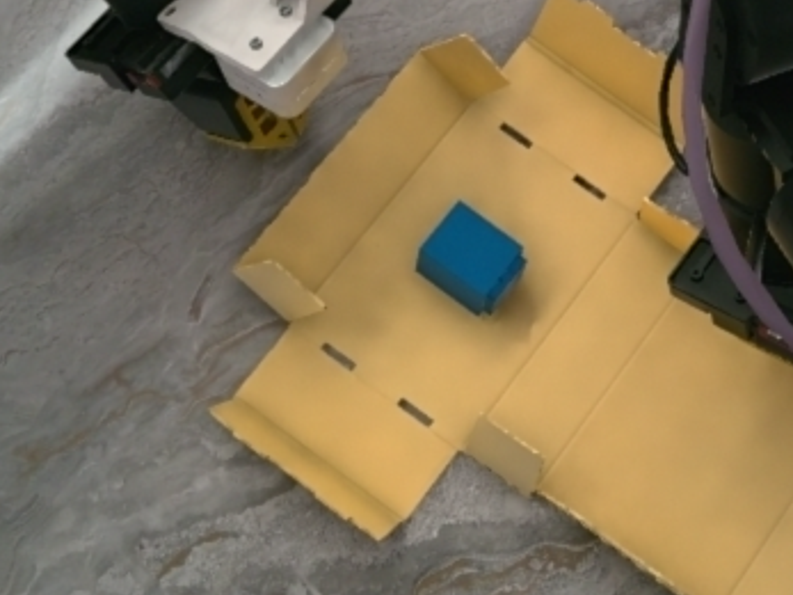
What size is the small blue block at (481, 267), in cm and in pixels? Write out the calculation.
True size: about 4.6 cm
Endpoints: (432, 231), (511, 290)
Size in pixels = sqrt((511 - 432)^2 + (290 - 231)^2) = 99 px
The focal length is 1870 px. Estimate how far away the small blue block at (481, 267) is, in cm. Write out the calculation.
Distance from the camera = focal length * true size / size in pixels = 1870 * 4.6 / 99 = 86.9 cm
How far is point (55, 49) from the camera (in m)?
0.915
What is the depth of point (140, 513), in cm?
84.3
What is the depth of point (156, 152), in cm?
90.4
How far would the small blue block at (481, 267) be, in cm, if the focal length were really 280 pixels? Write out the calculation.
Distance from the camera = focal length * true size / size in pixels = 280 * 4.6 / 99 = 13.0 cm
